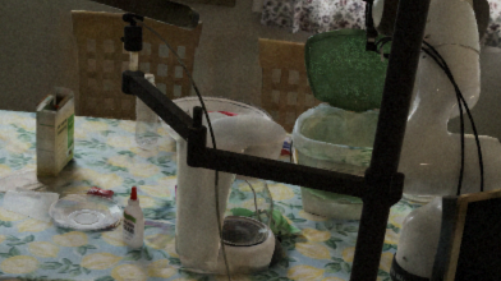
How much does the cardboard snack box measure along its longest side?
Somewhere around 24 cm.
